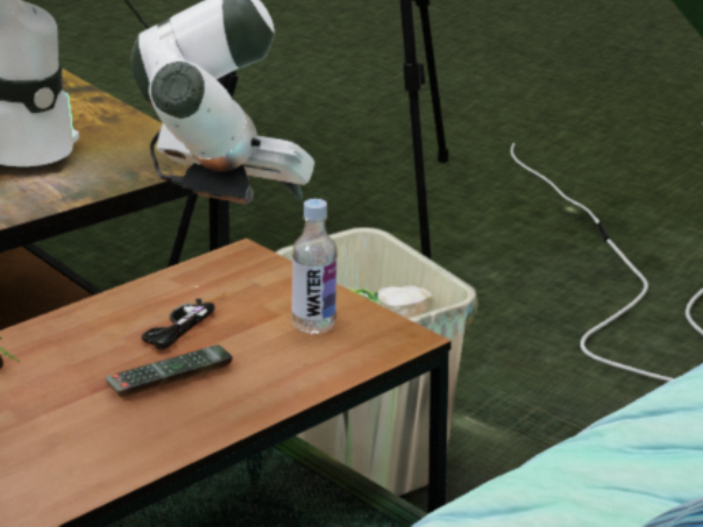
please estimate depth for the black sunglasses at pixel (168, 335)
8.5 ft

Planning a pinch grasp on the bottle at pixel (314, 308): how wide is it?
0.2 ft

